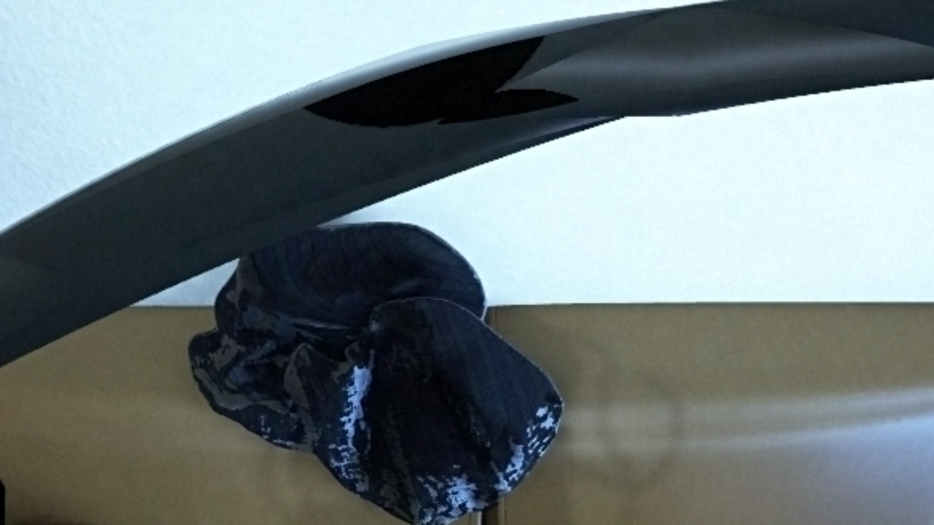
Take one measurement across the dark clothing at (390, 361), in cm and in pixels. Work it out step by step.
Physical size ≈ 24.7 cm
Edge pixels: (234, 269), (544, 452)
Size in pixels = √((544 - 234)² + (452 - 269)²) = 360 px
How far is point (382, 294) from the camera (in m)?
0.369
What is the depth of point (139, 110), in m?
0.347
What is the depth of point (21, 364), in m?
0.449
